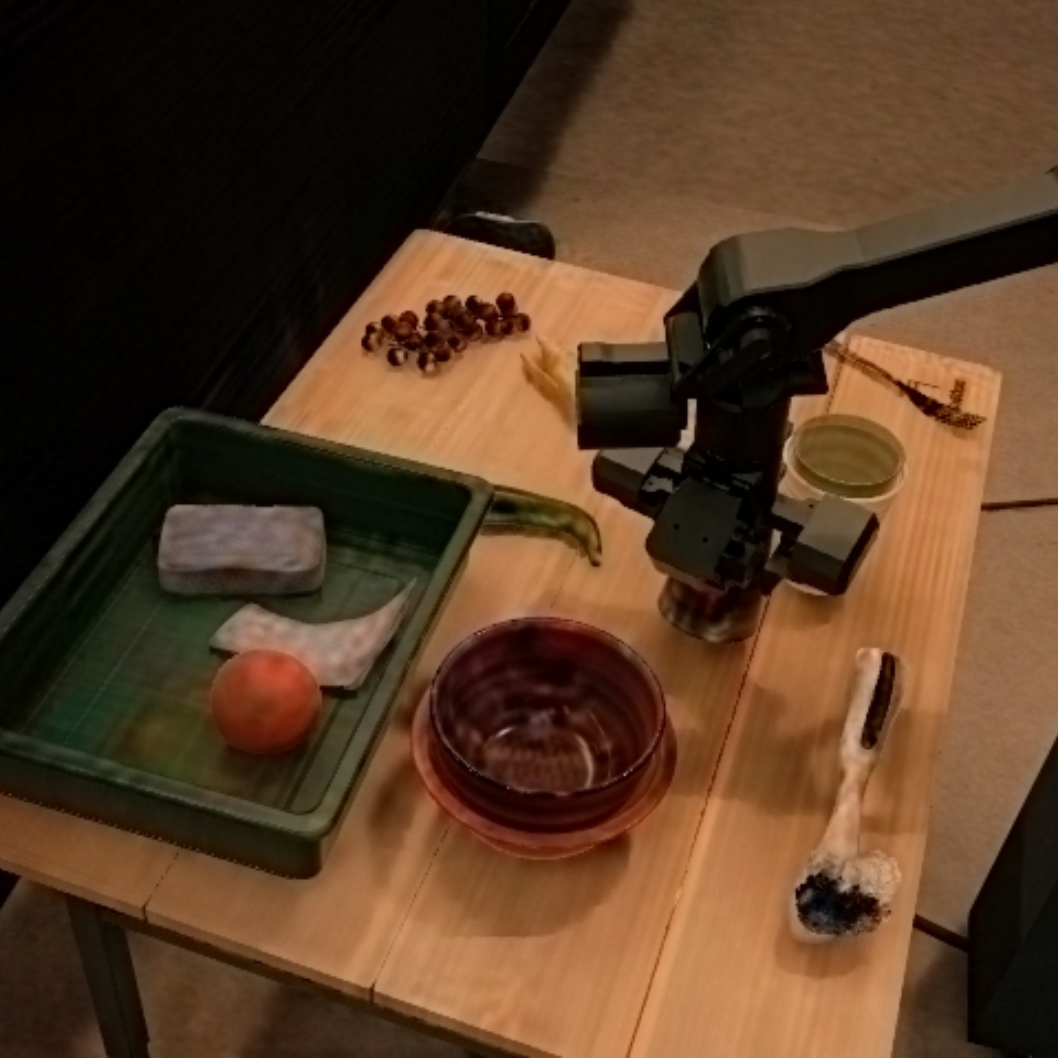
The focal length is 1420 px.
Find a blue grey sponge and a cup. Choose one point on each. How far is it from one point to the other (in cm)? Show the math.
Blue grey sponge: pixel (281, 563), depth ≈ 100.7 cm
Cup: pixel (858, 468), depth ≈ 106.6 cm
Difference across the image ≈ 42.7 cm
Depth difference = 106.6 - 100.7 = 5.9 cm
Distance = √(difference across the image² + depth difference²) = √(42.7² + 5.9²) = 43.1 cm
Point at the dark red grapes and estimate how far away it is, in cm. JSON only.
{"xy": [497, 327], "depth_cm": 128.2}
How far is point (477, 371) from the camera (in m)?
1.254
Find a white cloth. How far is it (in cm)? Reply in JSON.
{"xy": [331, 662], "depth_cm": 97.1}
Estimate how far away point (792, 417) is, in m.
1.240
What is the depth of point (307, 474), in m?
1.056
